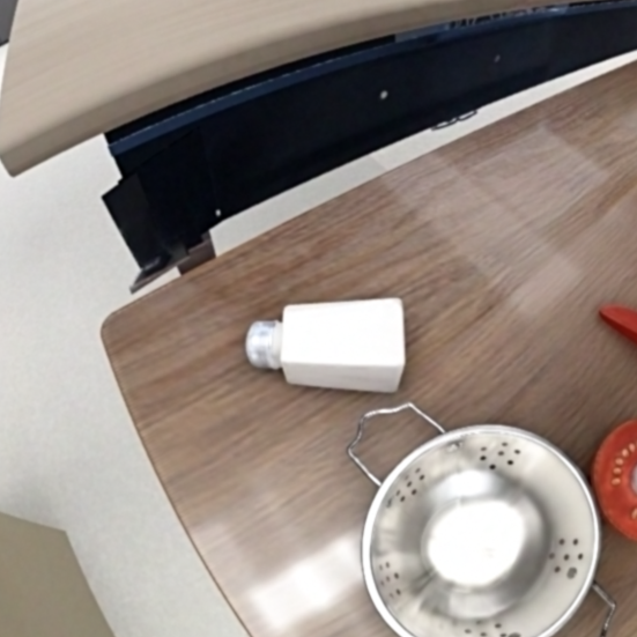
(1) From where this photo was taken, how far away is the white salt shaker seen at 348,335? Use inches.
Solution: 8 inches.
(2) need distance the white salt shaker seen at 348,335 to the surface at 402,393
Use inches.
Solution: 2 inches.
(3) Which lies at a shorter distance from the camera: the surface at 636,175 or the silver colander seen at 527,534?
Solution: The silver colander seen at 527,534.
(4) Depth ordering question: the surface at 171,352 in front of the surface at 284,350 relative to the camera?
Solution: Nope.
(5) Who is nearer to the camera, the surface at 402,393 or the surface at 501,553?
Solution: The surface at 501,553.
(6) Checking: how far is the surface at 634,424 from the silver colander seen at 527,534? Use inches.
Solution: 3 inches.
